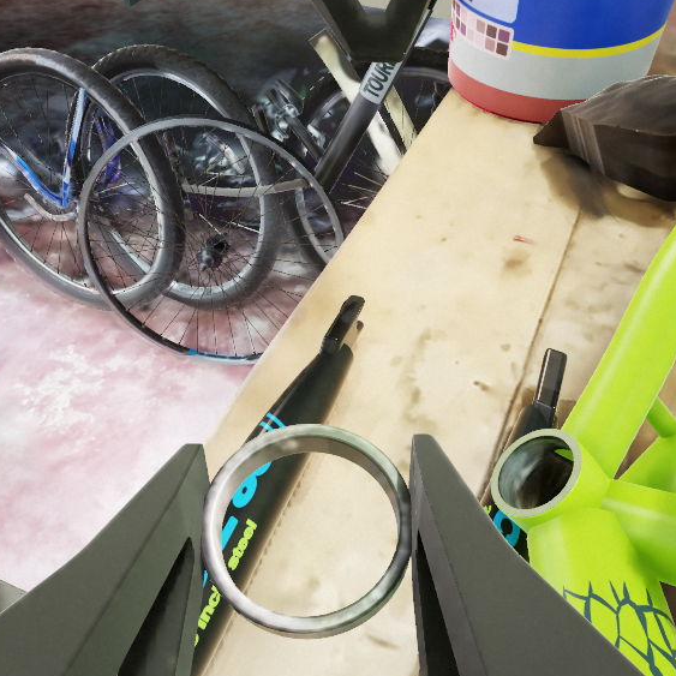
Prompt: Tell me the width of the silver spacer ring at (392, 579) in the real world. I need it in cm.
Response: 3.3 cm.

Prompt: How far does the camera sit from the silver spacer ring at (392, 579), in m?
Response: 0.110 m.

